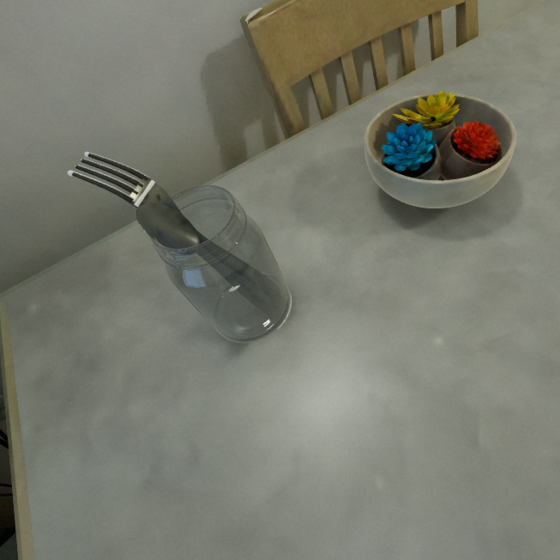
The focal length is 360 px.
Query: how far away is the silver fork at column 151, row 189 from the camera in this shot
[m] A rough figure will do. Tell me briefly.
Result: 0.27 metres from the camera.
Query: how far away is the spot at column 300, row 441 from the camera in this shot
[m] A rough figure will do. Tell me briefly.
Result: 0.29 metres from the camera.
Query: how far away is the spot at column 453, row 370 from the camera in this shot
[m] A rough figure will do. Tell me briefly.
Result: 0.29 metres from the camera.
Query: how far away is the spot at column 155, row 266 from the camera in this shot
[m] A rough figure will do. Tell me briefly.
Result: 0.44 metres from the camera.
Query: how far away is the wooden chair at column 313, row 24 from the camera in this shot
[m] A rough figure will do. Tell me briefly.
Result: 0.49 metres from the camera.
Query: how far away is the clear glass jar at column 221, row 278 from the camera in this shot
[m] A rough figure will do. Tell me briefly.
Result: 0.27 metres from the camera.
